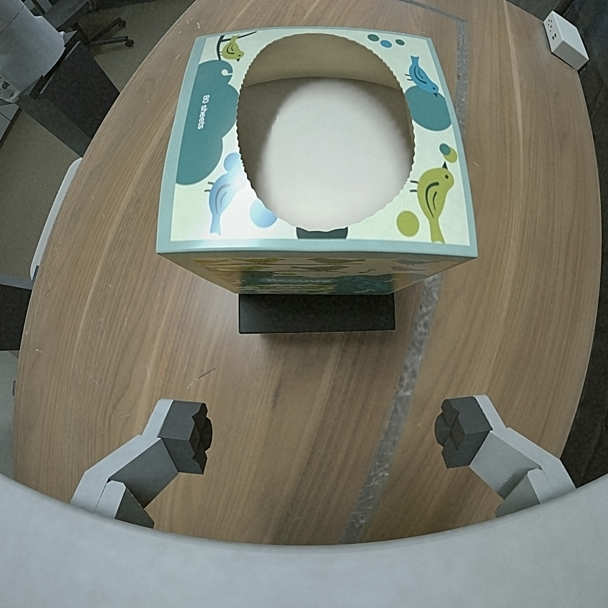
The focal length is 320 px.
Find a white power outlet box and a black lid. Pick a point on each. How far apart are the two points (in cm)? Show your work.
White power outlet box: at (554, 51), depth ≈ 32.8 cm
Black lid: at (310, 311), depth ≈ 22.3 cm
Offset across the image ≈ 69.3 cm
Depth offset = 32.8 - 22.3 = 10.5 cm
Straight-line distance = √(offset across the image² + depth offset²) = √(69.3² + 10.5²) = 70.1 cm
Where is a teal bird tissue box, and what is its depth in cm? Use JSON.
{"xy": [295, 171], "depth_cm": 12.9}
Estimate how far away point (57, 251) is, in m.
0.314
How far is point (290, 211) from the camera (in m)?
0.129
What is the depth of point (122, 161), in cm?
32.2
